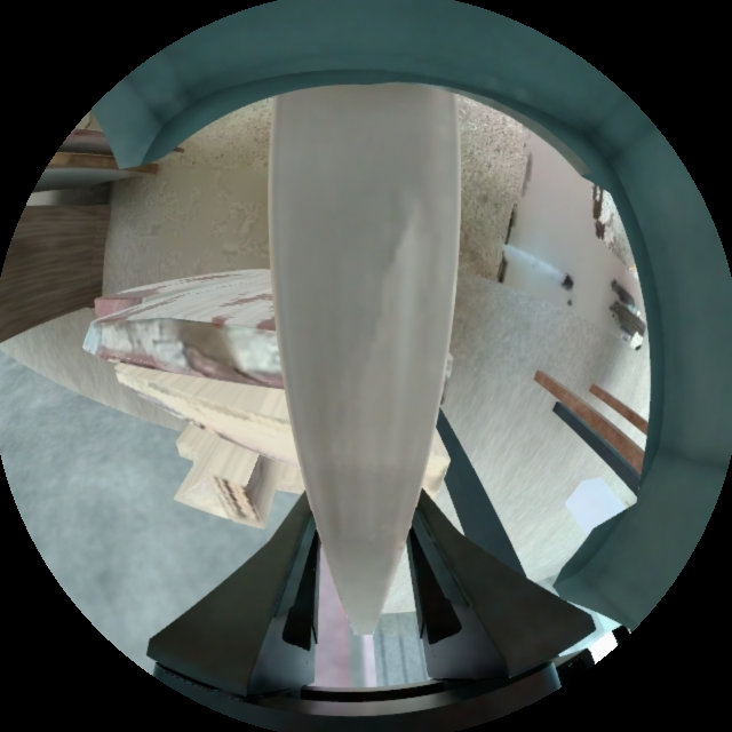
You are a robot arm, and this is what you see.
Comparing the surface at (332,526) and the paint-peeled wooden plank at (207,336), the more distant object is the paint-peeled wooden plank at (207,336).
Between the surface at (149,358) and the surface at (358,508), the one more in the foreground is the surface at (358,508).
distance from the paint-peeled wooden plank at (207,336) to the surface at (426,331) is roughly 100mm
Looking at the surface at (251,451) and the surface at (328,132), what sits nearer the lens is the surface at (328,132).
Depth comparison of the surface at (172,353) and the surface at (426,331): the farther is the surface at (172,353).
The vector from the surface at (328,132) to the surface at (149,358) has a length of 136mm.
